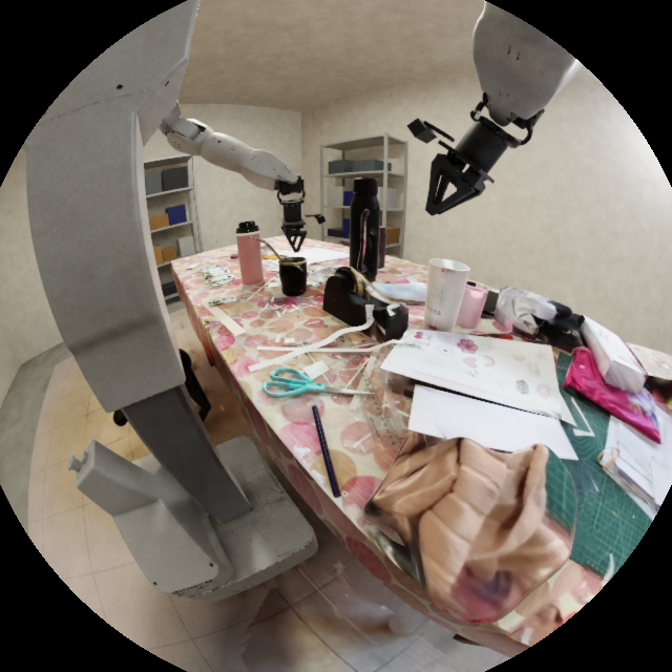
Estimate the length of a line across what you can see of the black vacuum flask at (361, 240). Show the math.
Actual span ~ 8.6 cm
Edge pixels: (349, 240), (379, 241)
Apparent span = sqrt((379 - 349)**2 + (241 - 240)**2) = 30 px
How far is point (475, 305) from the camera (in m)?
0.493
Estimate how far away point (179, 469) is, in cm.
41.0
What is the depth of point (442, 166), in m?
0.256
